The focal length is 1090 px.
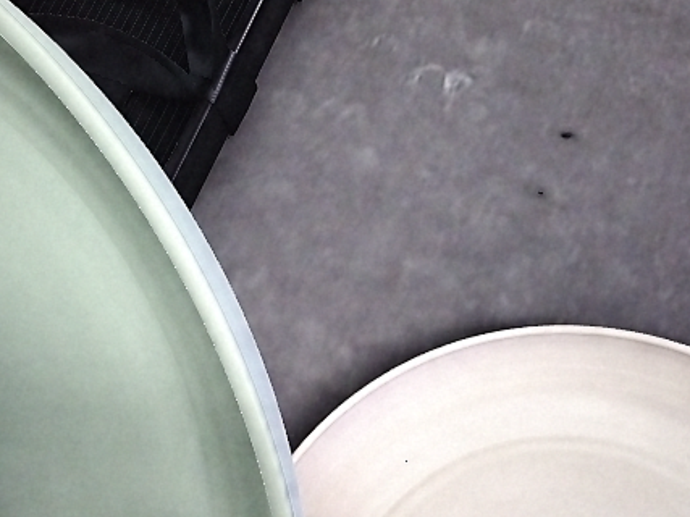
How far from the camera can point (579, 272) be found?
1.196ft

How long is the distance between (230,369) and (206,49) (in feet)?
0.907

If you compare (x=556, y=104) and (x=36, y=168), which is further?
(x=556, y=104)

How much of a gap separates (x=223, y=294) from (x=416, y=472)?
22.5 centimetres

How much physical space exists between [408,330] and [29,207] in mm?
219

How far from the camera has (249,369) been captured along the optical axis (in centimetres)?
12.7

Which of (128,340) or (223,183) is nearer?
(128,340)

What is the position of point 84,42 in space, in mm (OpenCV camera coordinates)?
(-98, -81, 407)

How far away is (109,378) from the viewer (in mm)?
165

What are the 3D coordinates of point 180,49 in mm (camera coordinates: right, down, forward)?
(-63, -80, 418)

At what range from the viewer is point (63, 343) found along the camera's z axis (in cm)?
16.7

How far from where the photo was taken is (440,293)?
1.216ft

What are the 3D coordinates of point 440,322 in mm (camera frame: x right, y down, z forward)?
(32, 21, 366)

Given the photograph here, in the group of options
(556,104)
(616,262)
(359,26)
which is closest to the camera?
(616,262)

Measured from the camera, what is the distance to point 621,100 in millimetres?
387

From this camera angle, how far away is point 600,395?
0.338m

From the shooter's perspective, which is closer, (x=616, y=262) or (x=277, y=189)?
(x=616, y=262)

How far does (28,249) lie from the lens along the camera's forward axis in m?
0.164

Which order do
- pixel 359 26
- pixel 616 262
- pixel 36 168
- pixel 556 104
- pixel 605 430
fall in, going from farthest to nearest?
pixel 359 26
pixel 556 104
pixel 616 262
pixel 605 430
pixel 36 168

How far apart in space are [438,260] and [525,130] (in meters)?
0.058

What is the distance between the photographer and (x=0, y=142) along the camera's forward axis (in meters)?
0.161

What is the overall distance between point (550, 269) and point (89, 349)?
0.751 ft

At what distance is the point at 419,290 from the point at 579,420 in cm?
7.0
